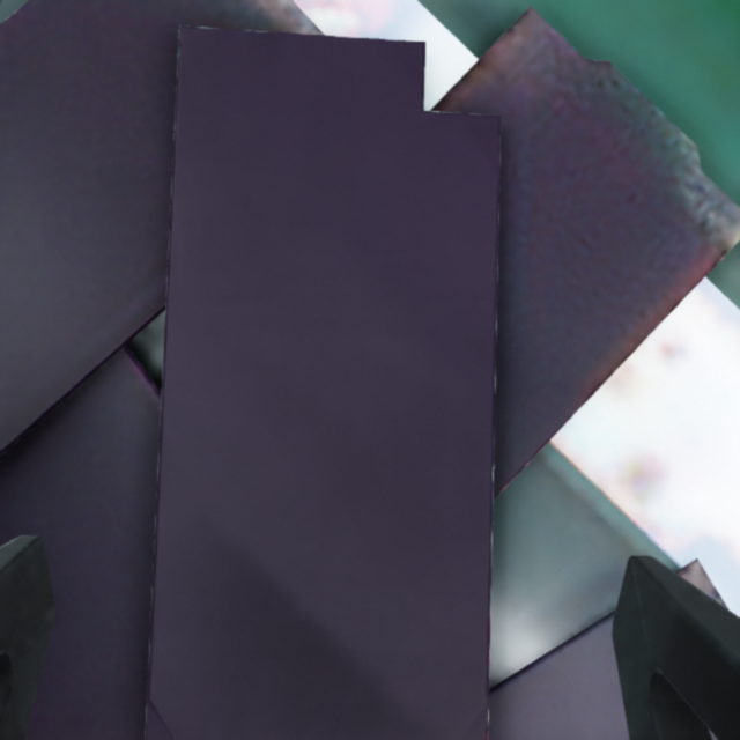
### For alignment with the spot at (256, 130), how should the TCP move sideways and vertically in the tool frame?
1.7 cm to the left, 4.0 cm up

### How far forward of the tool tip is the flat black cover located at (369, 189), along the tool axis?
7.7 cm

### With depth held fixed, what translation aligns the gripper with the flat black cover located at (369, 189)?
0.4 cm to the right, 3.0 cm up

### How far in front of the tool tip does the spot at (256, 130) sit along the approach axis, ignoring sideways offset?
8.2 cm

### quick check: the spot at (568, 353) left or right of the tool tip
right

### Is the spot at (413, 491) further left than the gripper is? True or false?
false

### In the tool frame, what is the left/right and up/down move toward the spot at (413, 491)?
1.3 cm to the right, 2.0 cm down

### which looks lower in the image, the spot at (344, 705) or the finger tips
the spot at (344, 705)

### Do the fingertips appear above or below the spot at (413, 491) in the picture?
below

